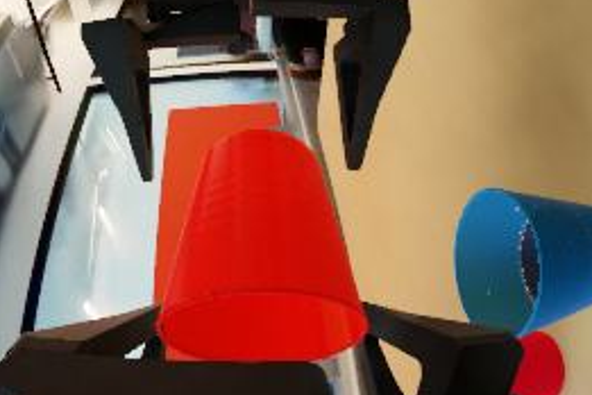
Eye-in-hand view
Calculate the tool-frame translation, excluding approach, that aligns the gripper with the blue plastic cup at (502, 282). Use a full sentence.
The gripper should go 5.6 inches to the right and 0.4 inches down.

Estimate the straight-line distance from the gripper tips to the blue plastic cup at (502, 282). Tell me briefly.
My estimate: 5.9 inches.

